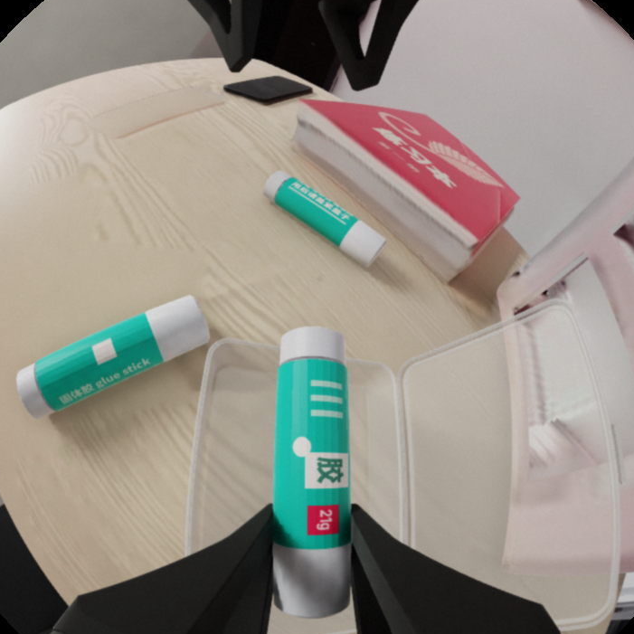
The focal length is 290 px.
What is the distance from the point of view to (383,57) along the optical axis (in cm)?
8.8

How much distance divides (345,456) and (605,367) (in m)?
0.181

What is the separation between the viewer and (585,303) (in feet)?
0.508

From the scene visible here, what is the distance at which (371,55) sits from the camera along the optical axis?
0.294ft

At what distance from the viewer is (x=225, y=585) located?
3.4 cm

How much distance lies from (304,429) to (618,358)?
7.70 inches

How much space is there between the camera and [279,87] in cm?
36.9

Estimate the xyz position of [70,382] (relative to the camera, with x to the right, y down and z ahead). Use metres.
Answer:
(-0.103, 0.026, 0.090)

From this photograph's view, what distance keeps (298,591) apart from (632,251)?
0.266 m

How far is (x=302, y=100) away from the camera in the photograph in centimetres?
22.4

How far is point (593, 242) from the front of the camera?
0.460 feet

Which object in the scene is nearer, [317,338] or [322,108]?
[317,338]

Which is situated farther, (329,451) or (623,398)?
(623,398)

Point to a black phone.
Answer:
[280, 85]

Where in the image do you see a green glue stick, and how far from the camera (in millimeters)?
[317, 576], 60 millimeters

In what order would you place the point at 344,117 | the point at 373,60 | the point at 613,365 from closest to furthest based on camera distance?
the point at 373,60 → the point at 613,365 → the point at 344,117

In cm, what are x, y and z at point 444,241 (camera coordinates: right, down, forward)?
(10.3, -6.1, 21.8)

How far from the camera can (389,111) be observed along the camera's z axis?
0.304m
